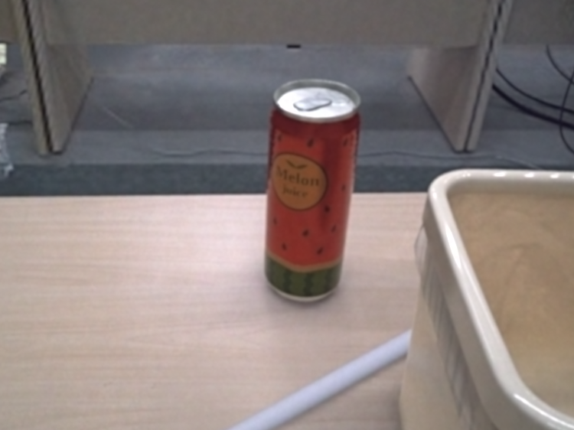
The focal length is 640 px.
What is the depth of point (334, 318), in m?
0.438
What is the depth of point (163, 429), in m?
0.368
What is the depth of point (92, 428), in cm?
36.9
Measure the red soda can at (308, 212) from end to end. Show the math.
Actual size ~ 15.1 cm
Edge pixels: (303, 301), (317, 80)
Size in pixels = sqrt((317 - 303)**2 + (301 - 80)**2) = 221 px
